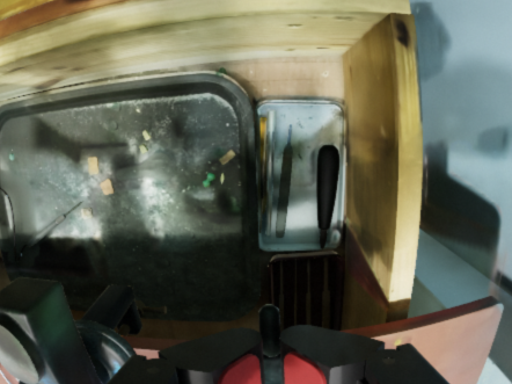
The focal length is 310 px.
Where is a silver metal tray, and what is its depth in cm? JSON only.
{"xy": [311, 123], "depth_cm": 37.1}
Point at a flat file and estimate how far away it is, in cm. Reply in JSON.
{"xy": [282, 219], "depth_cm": 38.3}
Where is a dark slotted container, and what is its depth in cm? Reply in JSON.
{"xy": [275, 266], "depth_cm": 39.5}
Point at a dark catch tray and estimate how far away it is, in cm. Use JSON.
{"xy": [50, 138], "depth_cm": 36.0}
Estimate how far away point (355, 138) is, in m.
0.339
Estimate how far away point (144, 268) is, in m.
0.387
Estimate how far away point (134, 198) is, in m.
0.374
